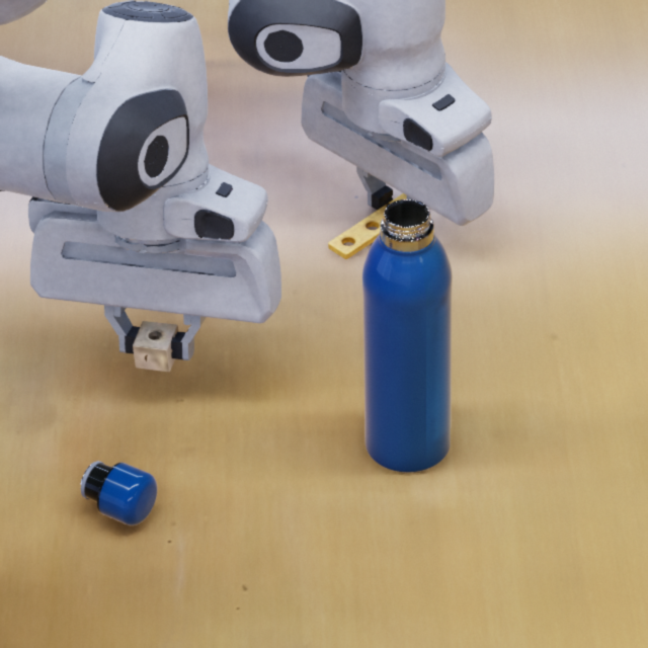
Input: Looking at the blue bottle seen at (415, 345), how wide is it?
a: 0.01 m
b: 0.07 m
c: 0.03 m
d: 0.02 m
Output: b
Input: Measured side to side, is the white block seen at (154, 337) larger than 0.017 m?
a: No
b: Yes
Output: b
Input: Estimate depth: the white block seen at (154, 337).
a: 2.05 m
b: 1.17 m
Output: a
